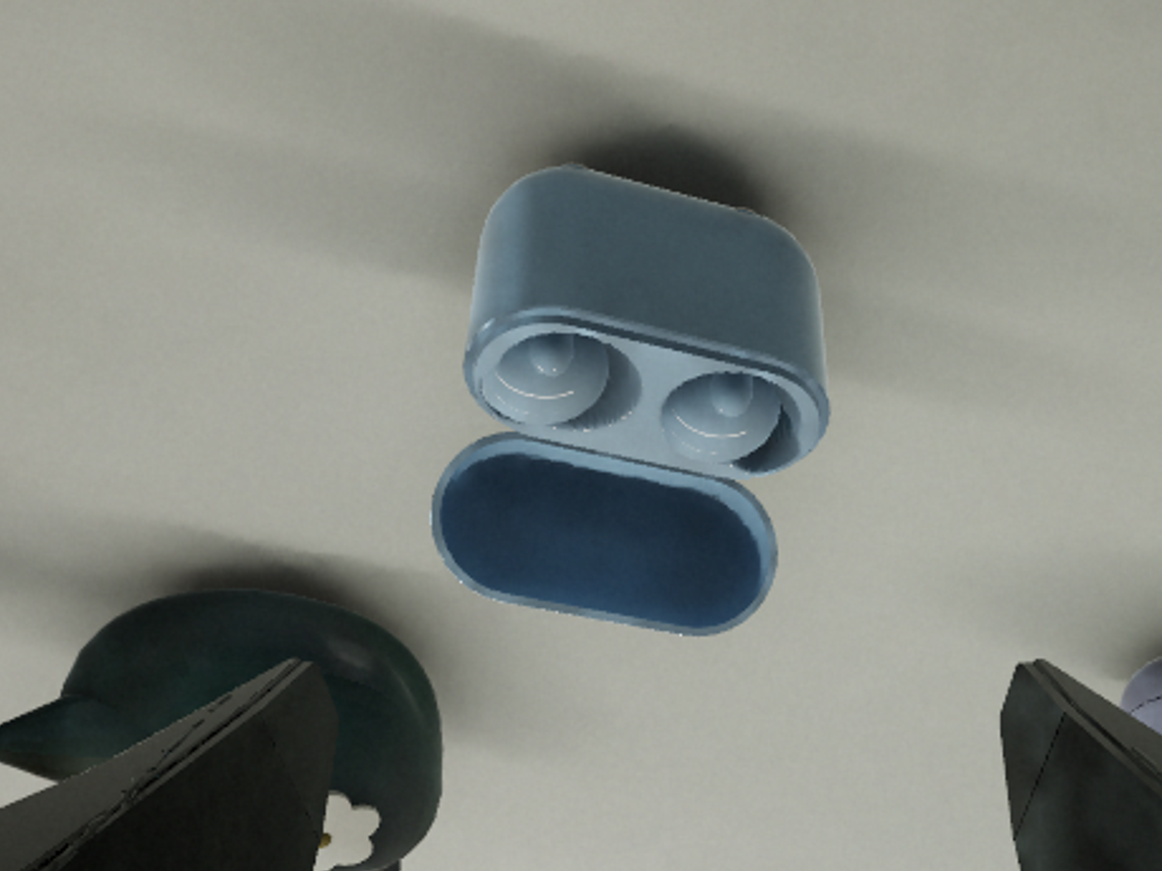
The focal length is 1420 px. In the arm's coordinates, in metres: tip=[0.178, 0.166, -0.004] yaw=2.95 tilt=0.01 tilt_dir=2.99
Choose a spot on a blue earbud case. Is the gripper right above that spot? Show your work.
Blue earbud case: at (579, 523)
Where the gripper would land: (666, 371)
Error right in the picture: about -0.012 m
Error up in the picture: about -0.031 m
Picture right, in the arm's axes = (cos(yaw), sin(yaw)) = (cos(2.95), sin(2.95)) = (-0.982, 0.190)
Picture up, in the arm's axes = (-sin(yaw), cos(yaw)) = (-0.190, -0.982)
Move = error right * picture right + error up * picture up = -0.012 * (-0.982, 0.190) + (-0.031) * (-0.190, -0.982) = (0.018, 0.028) m
New position = tip + move = (0.178, 0.166) + (0.018, 0.028) = (0.196, 0.194) m
Distance to move = sqrt(0.018^2 + 0.028^2) = 0.033 m
Lined up (within 0.02 m)? 0.033 >= 0.02, so no
